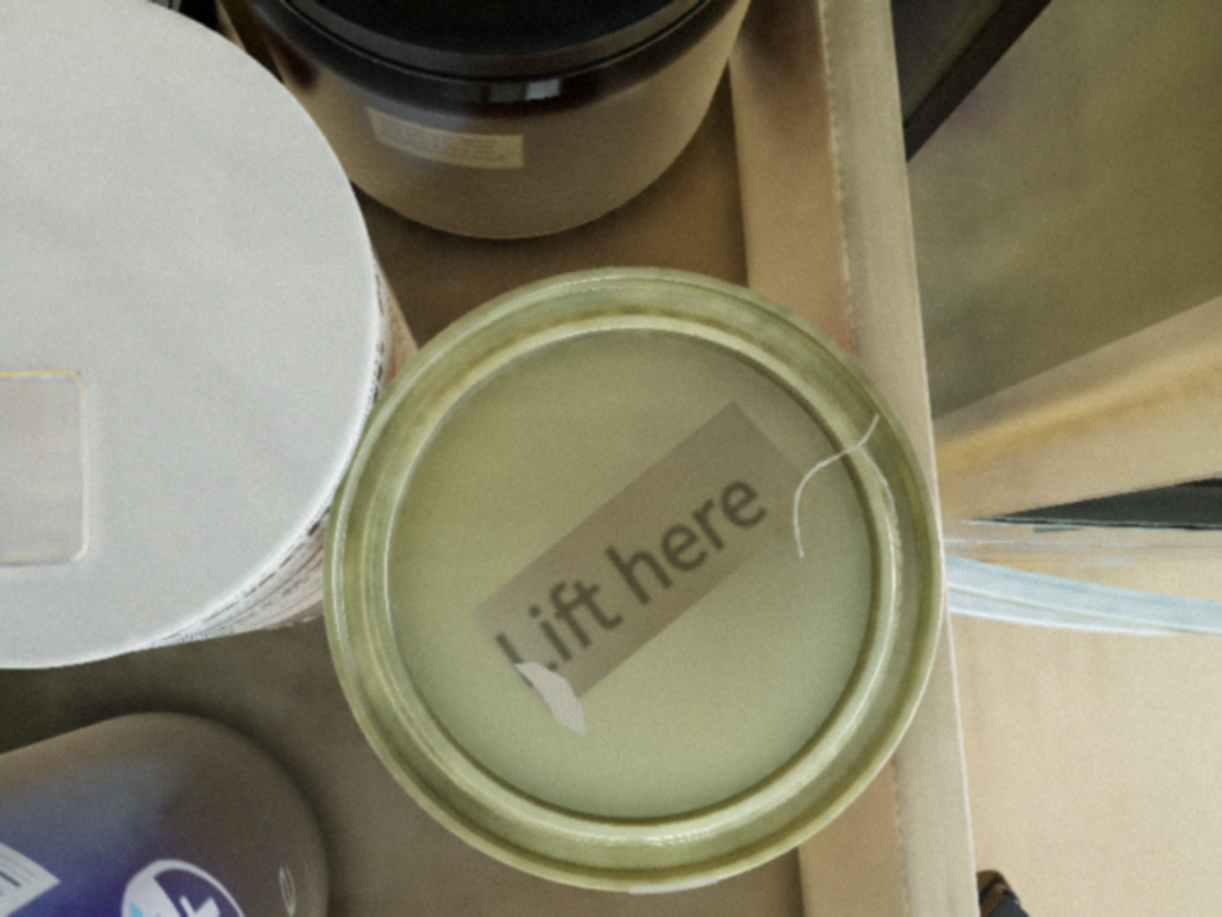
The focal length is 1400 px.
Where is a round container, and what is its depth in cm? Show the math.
Pixel: (579, 478)
Endpoints: (509, 865), (759, 294)
Apparent span = sqrt((759 - 509)^2 + (865 - 294)^2) = 623 px
Physical span ≈ 7.8 cm
Depth = focal length * physical span / apparent span = 1400 * 7.8 / 623 = 17.5 cm
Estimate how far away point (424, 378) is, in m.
0.178
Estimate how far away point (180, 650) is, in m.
0.298
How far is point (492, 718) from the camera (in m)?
0.175
